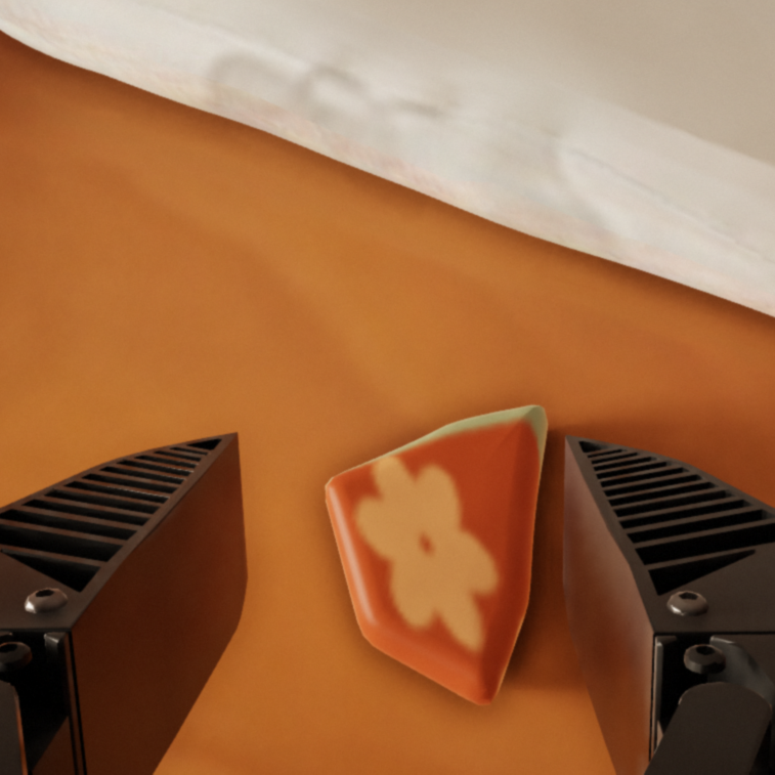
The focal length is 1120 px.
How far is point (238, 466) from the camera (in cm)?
16.0
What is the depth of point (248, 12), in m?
0.214
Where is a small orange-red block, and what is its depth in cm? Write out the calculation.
Position in the image: (471, 541)
Edges: (413, 669), (439, 428)
Size in pixels = sqrt((439 - 413)**2 + (669 - 428)**2) = 242 px
Actual size ~ 4.0 cm
Depth = focal length * actual size / size in pixels = 1120 * 4.0 / 242 = 18.5 cm
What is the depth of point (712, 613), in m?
0.105
